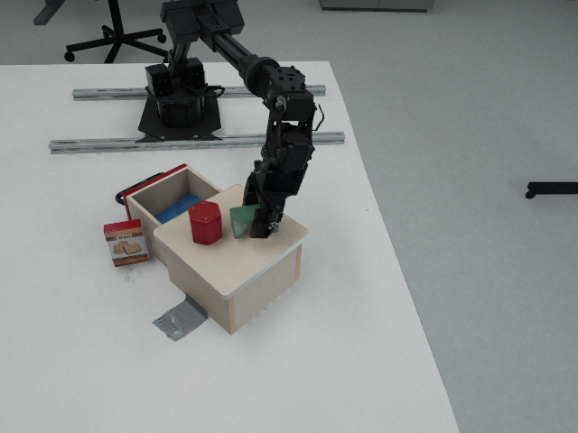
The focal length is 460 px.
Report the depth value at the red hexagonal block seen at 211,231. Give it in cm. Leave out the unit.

57.1

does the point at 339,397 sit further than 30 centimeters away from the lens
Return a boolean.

true

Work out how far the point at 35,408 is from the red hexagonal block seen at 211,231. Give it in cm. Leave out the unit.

28.5

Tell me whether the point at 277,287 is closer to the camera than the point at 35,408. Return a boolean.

false

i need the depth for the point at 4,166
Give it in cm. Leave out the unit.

85.2

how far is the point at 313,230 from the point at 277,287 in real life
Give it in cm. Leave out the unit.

15.4

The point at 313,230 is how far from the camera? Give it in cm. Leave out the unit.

76.5

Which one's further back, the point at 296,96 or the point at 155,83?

point at 155,83

